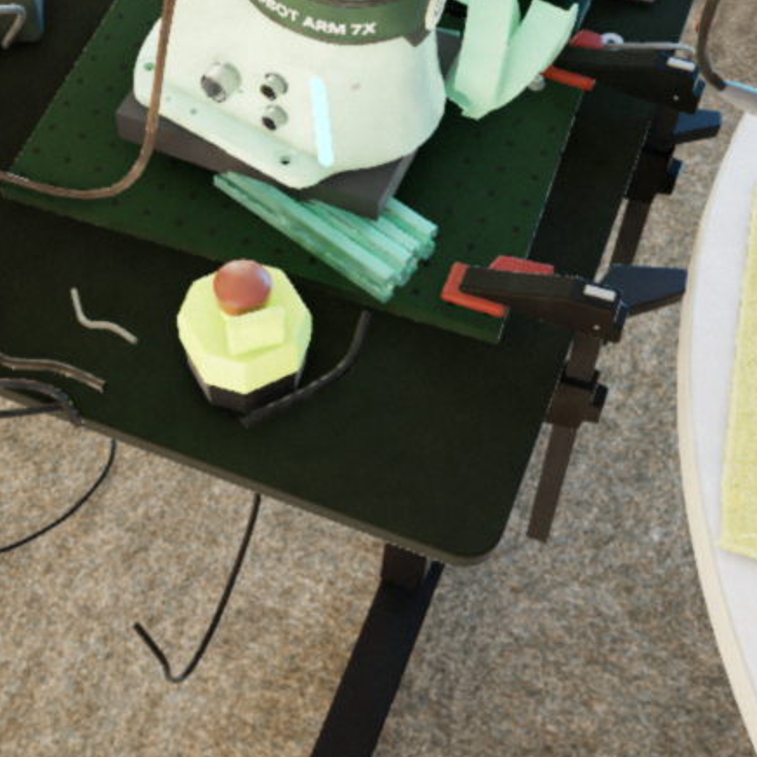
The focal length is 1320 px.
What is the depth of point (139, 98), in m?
0.945
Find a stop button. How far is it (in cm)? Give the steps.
Pixel: (268, 330)
Endpoints: (189, 363), (305, 305)
Size in the image = sqrt((305 - 189)^2 + (363 - 305)^2) = 130 px
True size: about 8.6 cm
Distance = focal length * true size / size in the image = 1320 * 8.6 / 130 = 87.3 cm
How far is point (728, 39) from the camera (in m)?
2.080
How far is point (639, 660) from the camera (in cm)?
154.3
